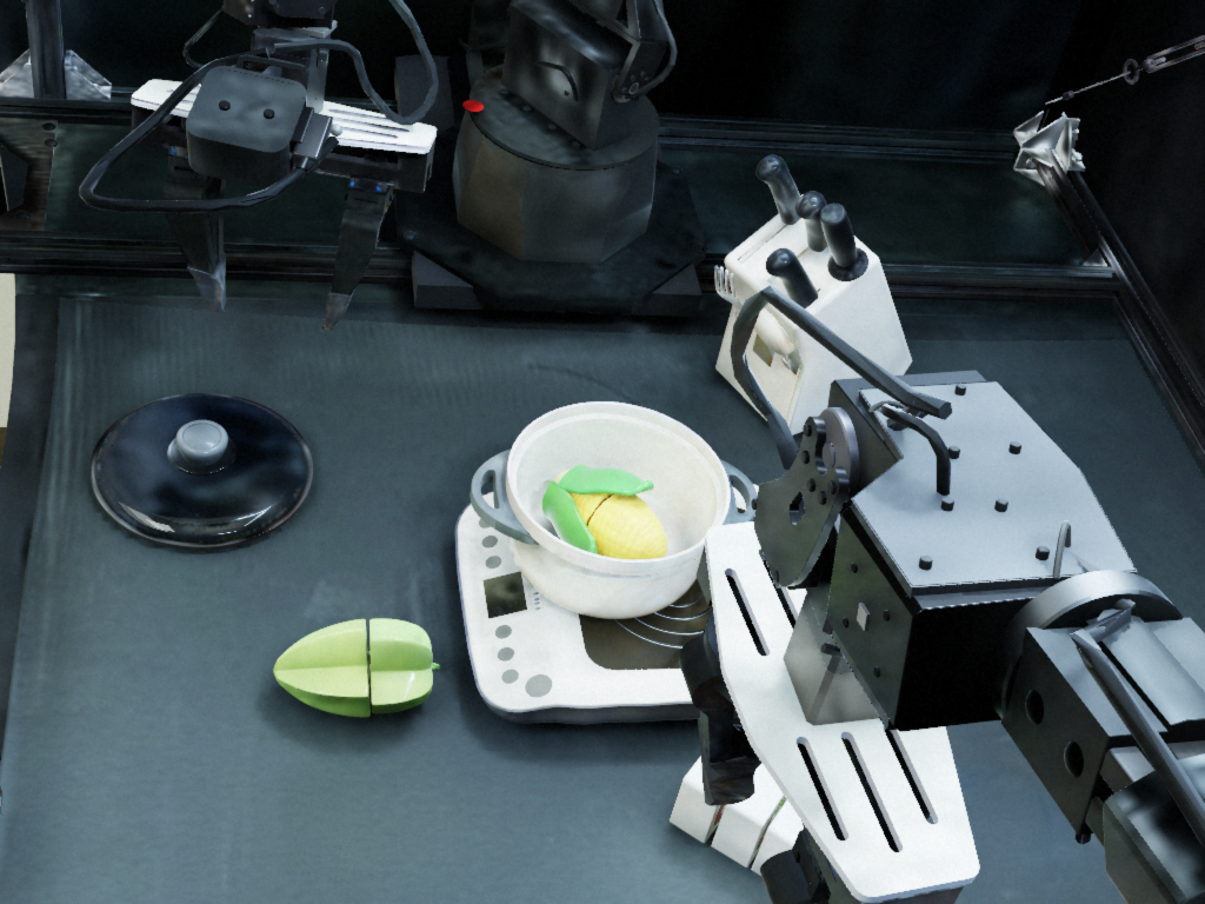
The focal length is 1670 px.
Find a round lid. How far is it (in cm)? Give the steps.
Position in the image: (235, 463)
Endpoints: (89, 472), (312, 472)
Span in the image = 312 - 89 = 223 px
Real span ~ 12.1 cm
Distance = focal length * real span / span in the image = 1670 * 12.1 / 223 = 90.6 cm
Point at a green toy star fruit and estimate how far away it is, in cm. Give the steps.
Position in the image: (390, 647)
Endpoints: (404, 621), (404, 709)
Span in the image = 709 - 621 = 88 px
Real span ~ 4.4 cm
Distance = focal length * real span / span in the image = 1670 * 4.4 / 88 = 83.5 cm
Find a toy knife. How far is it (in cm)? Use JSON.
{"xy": [807, 293], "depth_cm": 94.6}
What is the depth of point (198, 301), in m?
1.046
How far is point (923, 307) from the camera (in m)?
1.162
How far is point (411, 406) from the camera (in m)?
1.007
